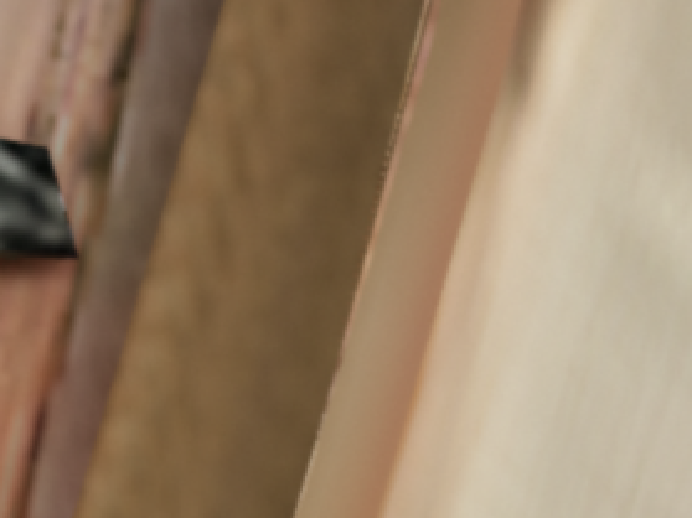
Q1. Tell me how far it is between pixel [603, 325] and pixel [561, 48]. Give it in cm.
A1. 1.3

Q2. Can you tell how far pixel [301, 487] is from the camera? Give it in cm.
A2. 11.4

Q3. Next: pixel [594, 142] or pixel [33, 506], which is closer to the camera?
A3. pixel [594, 142]

